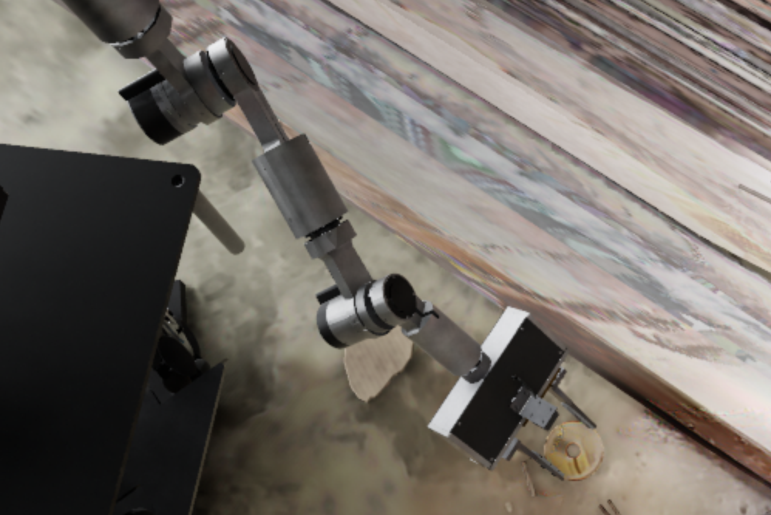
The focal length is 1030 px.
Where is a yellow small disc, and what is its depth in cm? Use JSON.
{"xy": [558, 458], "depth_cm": 122.6}
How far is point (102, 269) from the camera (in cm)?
97.6
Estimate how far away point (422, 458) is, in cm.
123.6
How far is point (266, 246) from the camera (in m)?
1.34
